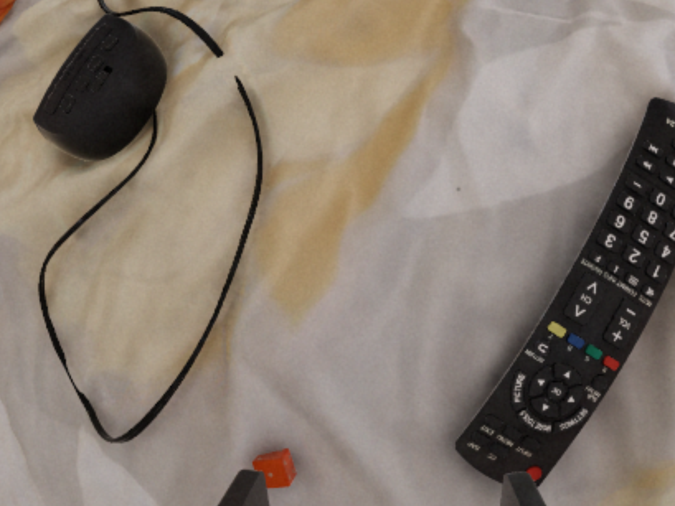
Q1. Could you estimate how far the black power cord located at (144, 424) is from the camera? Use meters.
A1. 0.183

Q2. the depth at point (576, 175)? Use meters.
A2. 0.198

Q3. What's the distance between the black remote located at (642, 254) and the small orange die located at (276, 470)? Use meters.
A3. 0.199

